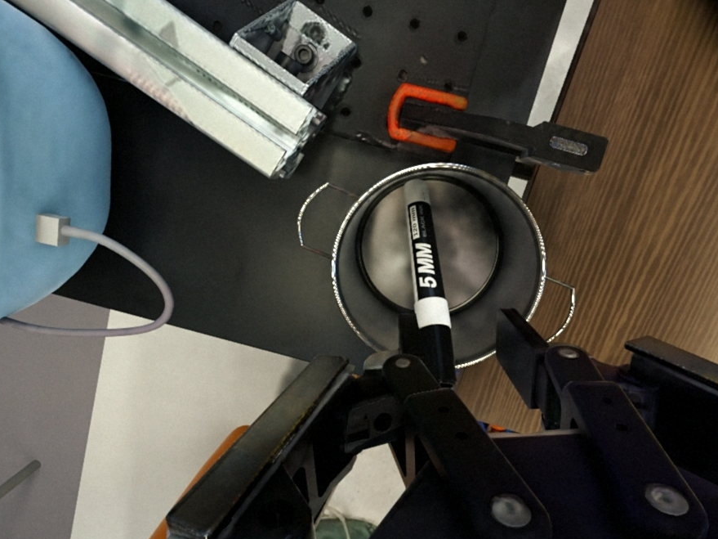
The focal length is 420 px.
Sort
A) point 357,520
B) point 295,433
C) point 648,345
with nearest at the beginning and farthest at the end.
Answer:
1. point 295,433
2. point 648,345
3. point 357,520

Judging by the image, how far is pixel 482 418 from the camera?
0.308 meters

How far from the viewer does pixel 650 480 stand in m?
0.069

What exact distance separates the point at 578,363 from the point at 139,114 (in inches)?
10.37

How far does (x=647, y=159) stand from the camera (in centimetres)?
26.1

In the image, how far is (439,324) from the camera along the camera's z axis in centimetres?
19.0

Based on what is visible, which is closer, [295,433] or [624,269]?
[295,433]

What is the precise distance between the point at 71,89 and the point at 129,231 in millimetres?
91

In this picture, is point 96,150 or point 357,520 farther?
point 357,520

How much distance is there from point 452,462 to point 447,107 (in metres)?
0.188

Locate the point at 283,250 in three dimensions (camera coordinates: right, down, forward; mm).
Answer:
(-46, -12, 264)

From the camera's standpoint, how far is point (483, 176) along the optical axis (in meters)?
0.177

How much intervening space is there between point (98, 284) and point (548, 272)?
0.295 m

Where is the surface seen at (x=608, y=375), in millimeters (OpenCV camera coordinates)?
(71, 30, 117)

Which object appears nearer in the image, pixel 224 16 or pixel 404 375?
pixel 404 375

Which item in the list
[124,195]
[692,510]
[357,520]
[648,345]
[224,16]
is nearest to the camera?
[692,510]

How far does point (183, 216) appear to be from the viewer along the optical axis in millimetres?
266

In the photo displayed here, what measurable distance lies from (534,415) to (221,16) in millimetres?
322

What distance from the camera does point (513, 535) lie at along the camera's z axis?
0.061m

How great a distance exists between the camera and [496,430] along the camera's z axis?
36.55 inches

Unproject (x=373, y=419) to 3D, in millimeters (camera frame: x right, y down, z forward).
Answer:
(4, 41, 115)

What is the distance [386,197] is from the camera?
0.818ft

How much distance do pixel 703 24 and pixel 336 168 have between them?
0.237 meters
